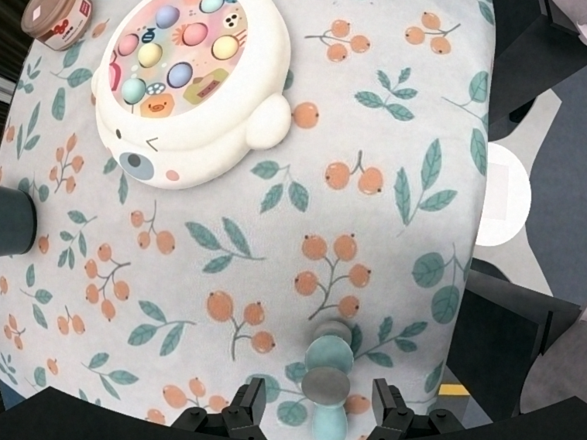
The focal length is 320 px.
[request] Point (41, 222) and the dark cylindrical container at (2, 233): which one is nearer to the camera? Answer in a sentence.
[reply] The dark cylindrical container at (2, 233) sits closer.
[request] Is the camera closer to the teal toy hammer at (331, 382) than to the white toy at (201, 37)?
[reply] yes
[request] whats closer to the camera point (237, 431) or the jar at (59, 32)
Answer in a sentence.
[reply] Point (237, 431) is closer.
